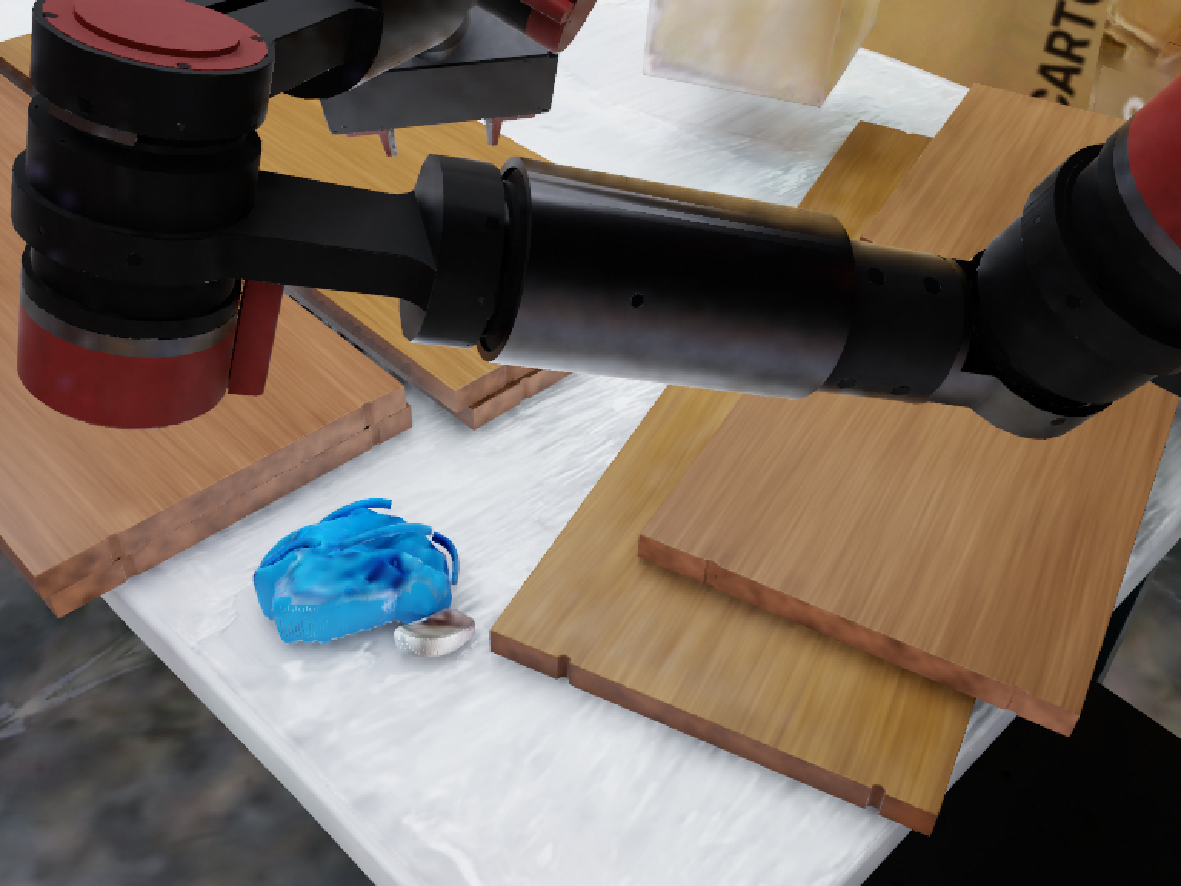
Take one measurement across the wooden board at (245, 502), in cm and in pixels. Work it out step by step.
True size ≈ 31.7 cm
Opposite edges: (50, 609), (411, 413)
Apparent size = sqrt((411 - 50)^2 + (609 - 413)^2) = 411 px
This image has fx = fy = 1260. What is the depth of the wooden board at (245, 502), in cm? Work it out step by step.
Distance = focal length * true size / apparent size = 1260 * 31.7 / 411 = 97.2 cm
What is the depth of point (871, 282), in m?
0.427
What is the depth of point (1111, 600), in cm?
88.0
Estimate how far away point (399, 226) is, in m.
0.389
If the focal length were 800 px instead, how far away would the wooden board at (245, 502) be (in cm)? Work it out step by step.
Distance = focal length * true size / apparent size = 800 * 31.7 / 411 = 61.7 cm
